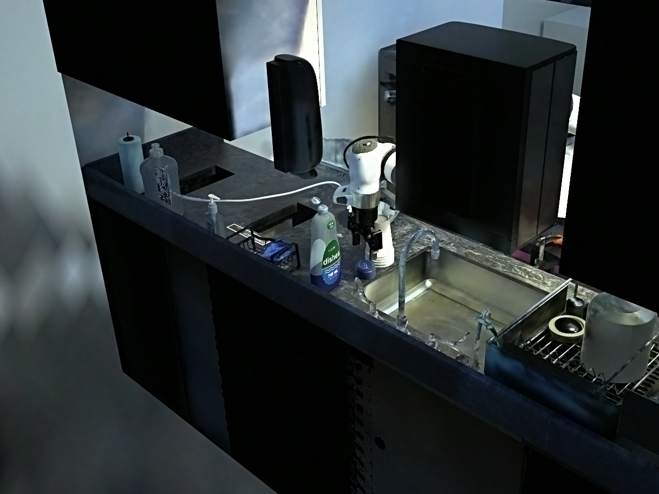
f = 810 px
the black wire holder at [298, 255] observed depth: 2.42 meters
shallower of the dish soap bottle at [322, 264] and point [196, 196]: the dish soap bottle at [322, 264]
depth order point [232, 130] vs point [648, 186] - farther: point [232, 130]
